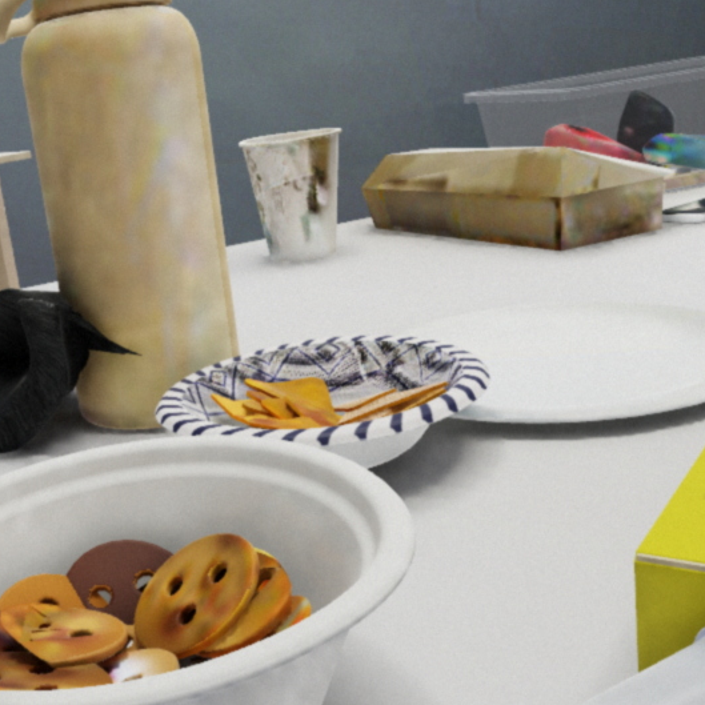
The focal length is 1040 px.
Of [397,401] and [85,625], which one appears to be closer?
[85,625]

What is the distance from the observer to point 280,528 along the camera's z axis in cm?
30.3

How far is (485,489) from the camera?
41.6 cm

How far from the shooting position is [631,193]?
2.806ft

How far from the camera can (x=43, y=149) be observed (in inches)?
19.44

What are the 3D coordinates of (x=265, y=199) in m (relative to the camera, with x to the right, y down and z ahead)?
(-0.078, -0.134, 0.907)

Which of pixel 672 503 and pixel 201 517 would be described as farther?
pixel 201 517

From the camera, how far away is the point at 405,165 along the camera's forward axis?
99.3 centimetres

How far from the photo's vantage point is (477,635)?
31.6 cm

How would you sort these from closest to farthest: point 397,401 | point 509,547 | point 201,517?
point 201,517 < point 509,547 < point 397,401

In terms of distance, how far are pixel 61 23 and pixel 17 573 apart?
0.930 ft

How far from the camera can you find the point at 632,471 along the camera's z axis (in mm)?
422

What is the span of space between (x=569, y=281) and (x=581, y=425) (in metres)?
0.282

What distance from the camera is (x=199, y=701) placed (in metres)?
0.206

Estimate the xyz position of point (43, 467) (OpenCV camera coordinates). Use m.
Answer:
(-0.096, 0.036, 0.311)

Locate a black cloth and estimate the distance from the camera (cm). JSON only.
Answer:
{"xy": [40, 345], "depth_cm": 47.8}

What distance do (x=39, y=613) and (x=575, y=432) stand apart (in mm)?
266

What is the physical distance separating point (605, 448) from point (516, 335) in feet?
0.586

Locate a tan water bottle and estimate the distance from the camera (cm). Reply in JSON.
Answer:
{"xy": [163, 193], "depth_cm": 49.1}
